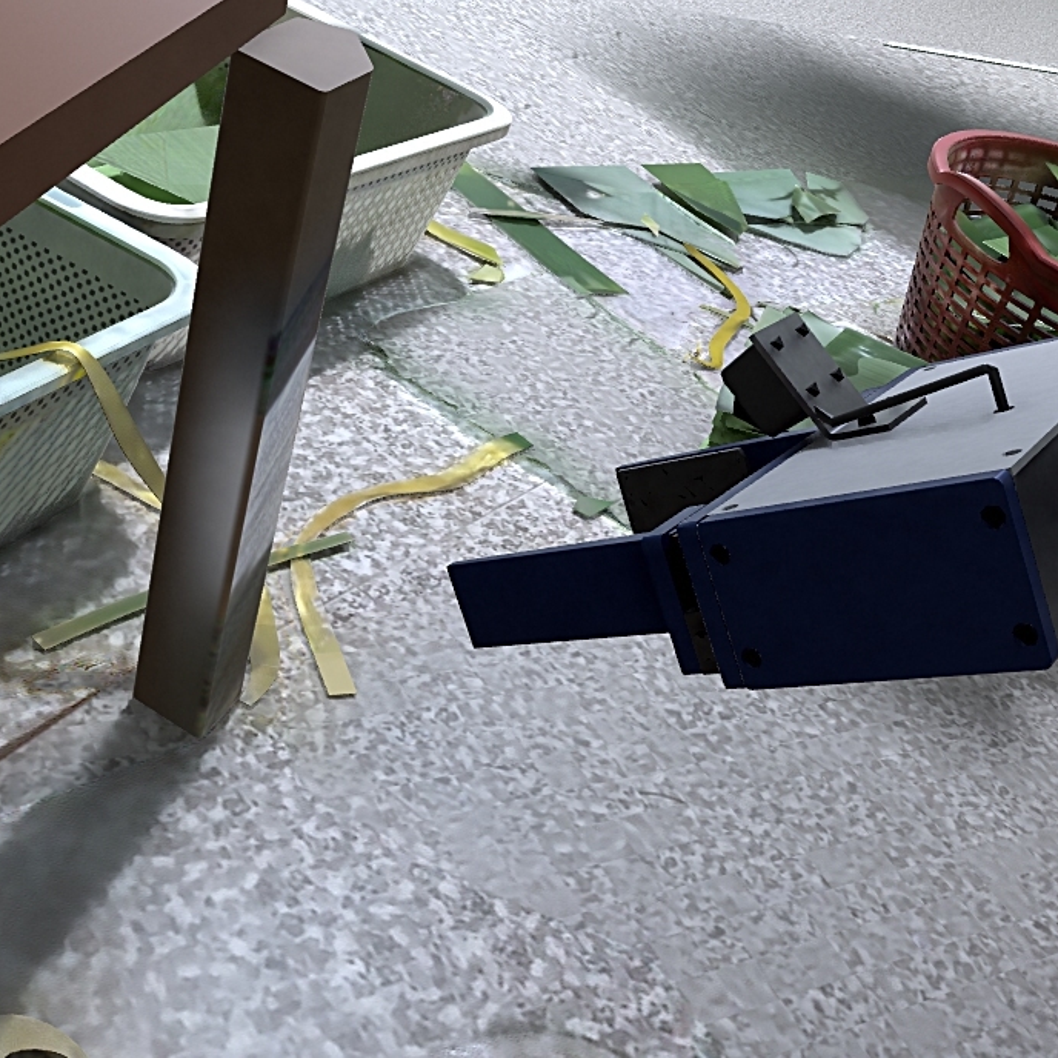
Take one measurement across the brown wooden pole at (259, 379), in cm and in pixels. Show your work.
Actual span ~ 6.4 cm
Edge pixels: (183, 363), (305, 389)
Span in pixels = sqrt((305 - 183)**2 + (389 - 363)**2) = 125 px
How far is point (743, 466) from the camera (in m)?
0.490
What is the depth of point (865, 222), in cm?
188.6
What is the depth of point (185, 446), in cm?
76.0
